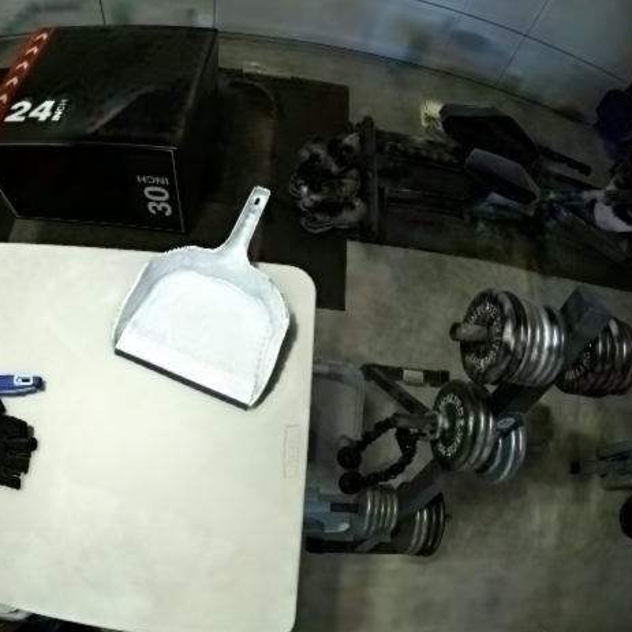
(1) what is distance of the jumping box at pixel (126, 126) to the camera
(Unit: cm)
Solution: 124.7
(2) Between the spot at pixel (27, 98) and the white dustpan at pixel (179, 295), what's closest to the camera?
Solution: white dustpan at pixel (179, 295)
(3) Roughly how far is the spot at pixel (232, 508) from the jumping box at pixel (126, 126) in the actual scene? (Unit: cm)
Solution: 115.2
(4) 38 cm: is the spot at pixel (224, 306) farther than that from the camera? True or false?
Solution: True.
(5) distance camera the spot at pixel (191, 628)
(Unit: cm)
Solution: 54.5
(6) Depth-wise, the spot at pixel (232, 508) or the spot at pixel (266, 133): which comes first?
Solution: spot at pixel (232, 508)
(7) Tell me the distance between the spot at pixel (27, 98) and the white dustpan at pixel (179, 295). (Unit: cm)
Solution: 115.0
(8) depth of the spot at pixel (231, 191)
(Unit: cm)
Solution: 180.8
